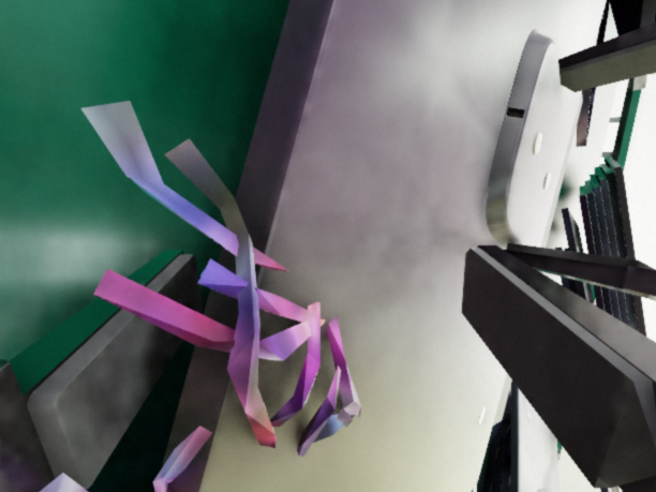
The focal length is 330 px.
Distance of pixel (429, 316) from the lens, in inches? -> approx. 3.6in
What's the camera's distance to pixel (202, 257), in inches? -> approx. 3.9in
How far is pixel (70, 56) from where the picture was taken, in inches? -> approx. 2.7in
camera to pixel (489, 35) distance pls
(Unit: inches) -> approx. 3.3in
